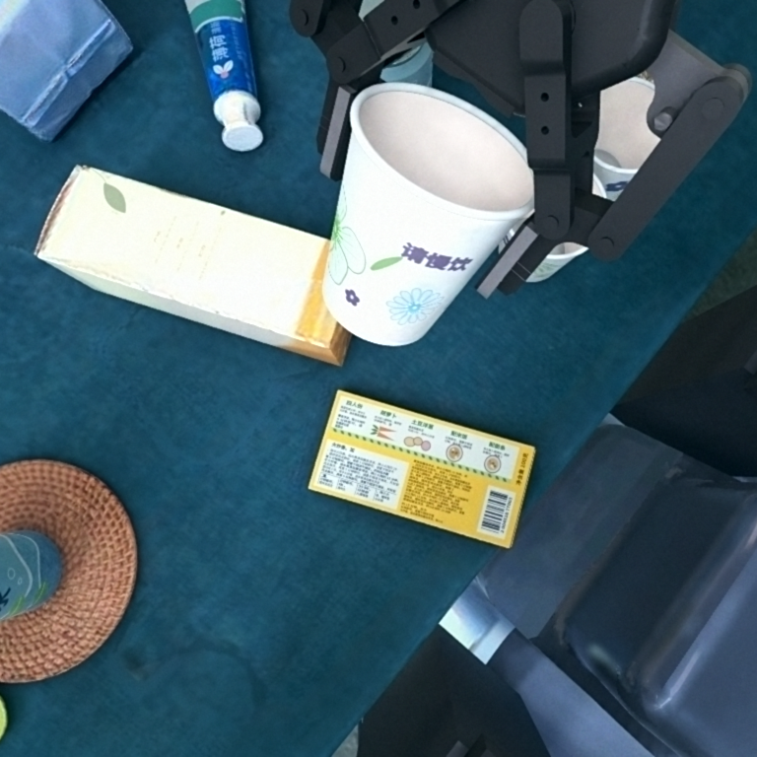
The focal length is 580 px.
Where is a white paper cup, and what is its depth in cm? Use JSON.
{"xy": [392, 245], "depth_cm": 20.2}
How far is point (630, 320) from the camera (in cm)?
46.8
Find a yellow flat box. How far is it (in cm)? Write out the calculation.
Pixel: (357, 458)
Endpoints: (322, 439), (523, 498)
Size in the image = √((523 − 322)² + (498 − 439)²) = 209 px
True size ≈ 15.3 cm
Distance from the camera = focal length × true size ÷ size in the image = 580 × 15.3 ÷ 209 = 42.5 cm
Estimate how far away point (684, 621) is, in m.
0.414
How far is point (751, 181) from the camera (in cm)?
48.9
